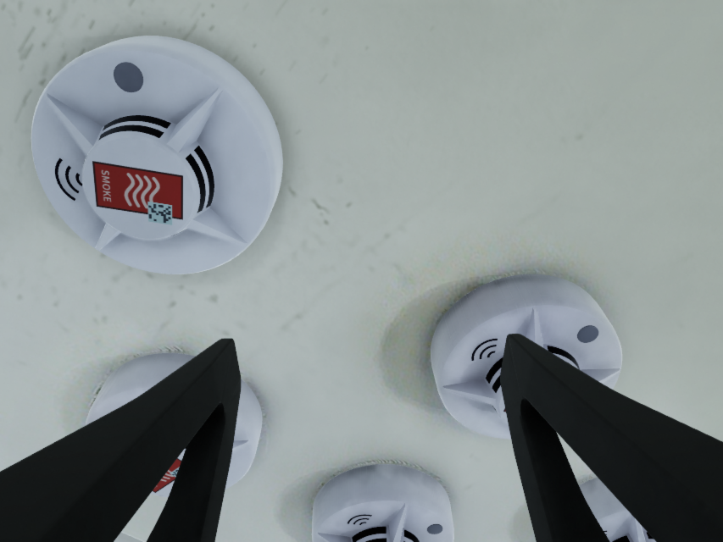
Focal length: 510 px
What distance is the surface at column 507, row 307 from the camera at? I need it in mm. 243 millimeters
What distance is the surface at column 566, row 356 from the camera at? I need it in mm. 249 millimeters
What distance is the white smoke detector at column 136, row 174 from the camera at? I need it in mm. 184 millimeters
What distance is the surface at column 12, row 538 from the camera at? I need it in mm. 49 millimeters
